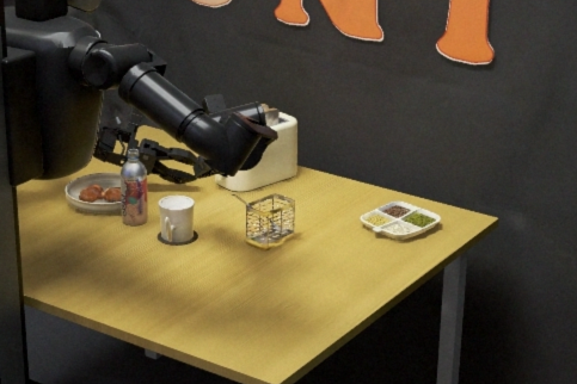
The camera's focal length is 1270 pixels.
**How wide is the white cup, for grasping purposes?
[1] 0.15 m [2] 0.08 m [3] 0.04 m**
2

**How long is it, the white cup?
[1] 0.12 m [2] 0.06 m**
1

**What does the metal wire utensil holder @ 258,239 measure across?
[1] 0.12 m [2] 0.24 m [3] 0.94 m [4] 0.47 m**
1

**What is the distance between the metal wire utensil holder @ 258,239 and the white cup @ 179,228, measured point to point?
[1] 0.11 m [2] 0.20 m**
2

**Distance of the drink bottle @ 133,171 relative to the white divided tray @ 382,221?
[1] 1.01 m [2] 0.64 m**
2

